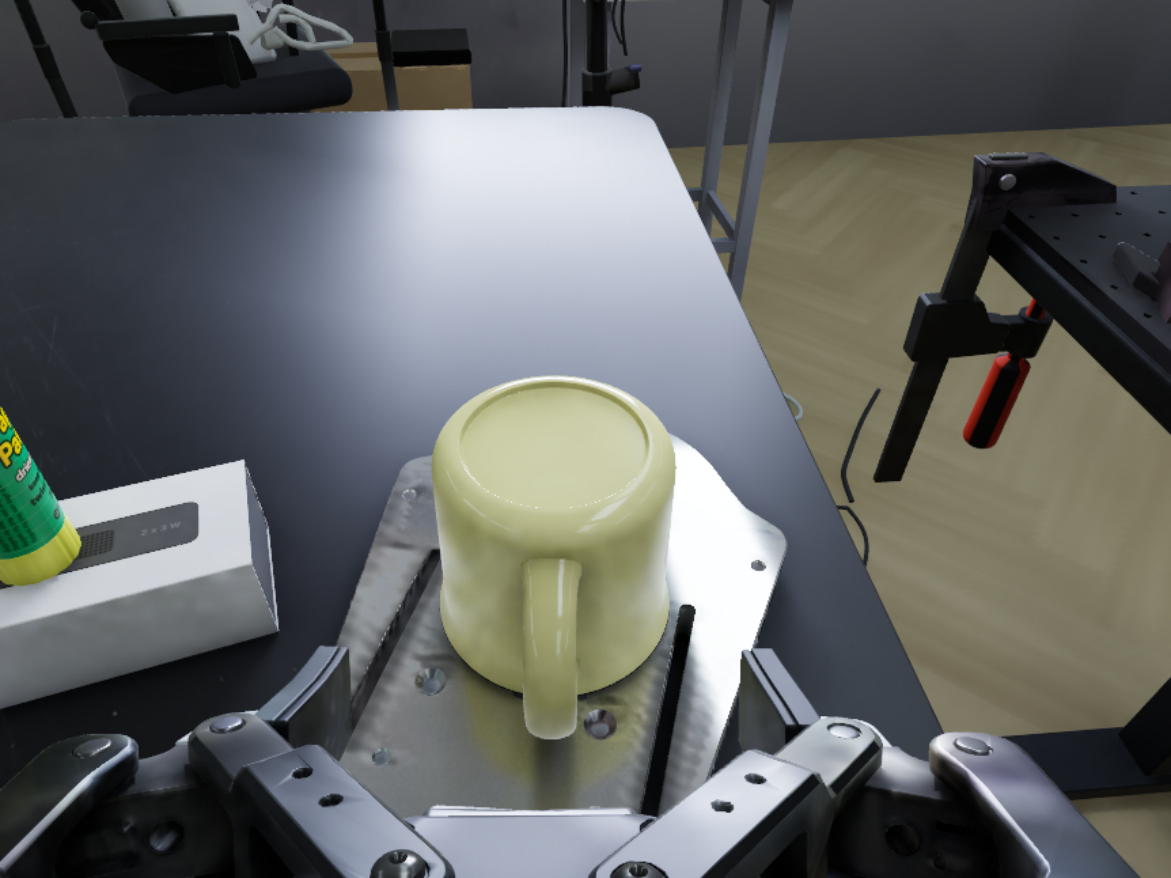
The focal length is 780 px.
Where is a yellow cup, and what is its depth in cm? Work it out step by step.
Location: (525, 480)
Edge pixels: (554, 375), (554, 739)
Size in the image = 739 - 375 = 364 px
True size: about 12.8 cm
Depth = focal length * true size / size in the image = 780 * 12.8 / 364 = 27.4 cm
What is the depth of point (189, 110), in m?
1.604
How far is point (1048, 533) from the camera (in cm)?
136.8
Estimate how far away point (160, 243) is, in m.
0.603
